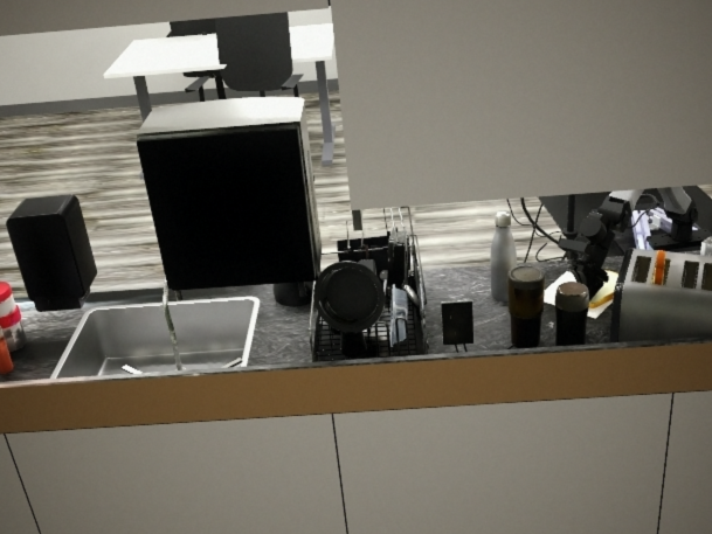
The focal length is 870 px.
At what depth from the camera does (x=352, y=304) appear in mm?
2173

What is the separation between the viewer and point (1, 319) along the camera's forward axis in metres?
2.378

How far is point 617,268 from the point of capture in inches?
100.10

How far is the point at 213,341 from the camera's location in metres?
2.636

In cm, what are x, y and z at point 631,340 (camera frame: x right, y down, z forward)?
(67.3, 18.0, 213.0)

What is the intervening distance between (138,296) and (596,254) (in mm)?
1342

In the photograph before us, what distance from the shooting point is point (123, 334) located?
263.0 centimetres

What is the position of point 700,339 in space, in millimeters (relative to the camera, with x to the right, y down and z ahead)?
(800, 168, 2026)

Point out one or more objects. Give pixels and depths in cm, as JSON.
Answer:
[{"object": "black pan", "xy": [350, 293], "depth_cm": 216.8}, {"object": "grey bottle", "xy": [504, 252], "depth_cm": 235.4}, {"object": "orange cylinder", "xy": [5, 362], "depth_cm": 232.5}, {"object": "lidded cylinder", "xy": [568, 309], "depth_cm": 212.2}, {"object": "brown container", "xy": [532, 302], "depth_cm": 214.4}]

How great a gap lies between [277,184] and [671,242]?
1.446m

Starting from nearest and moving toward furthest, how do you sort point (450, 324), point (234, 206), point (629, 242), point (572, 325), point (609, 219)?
point (234, 206)
point (450, 324)
point (572, 325)
point (609, 219)
point (629, 242)

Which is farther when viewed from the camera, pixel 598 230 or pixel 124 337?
pixel 124 337

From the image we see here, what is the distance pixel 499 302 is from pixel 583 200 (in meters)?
0.951

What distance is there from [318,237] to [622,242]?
4.217 feet

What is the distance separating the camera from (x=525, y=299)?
214.0cm

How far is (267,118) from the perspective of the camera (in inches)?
72.28

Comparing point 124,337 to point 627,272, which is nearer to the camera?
point 627,272

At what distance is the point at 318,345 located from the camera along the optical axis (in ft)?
7.337
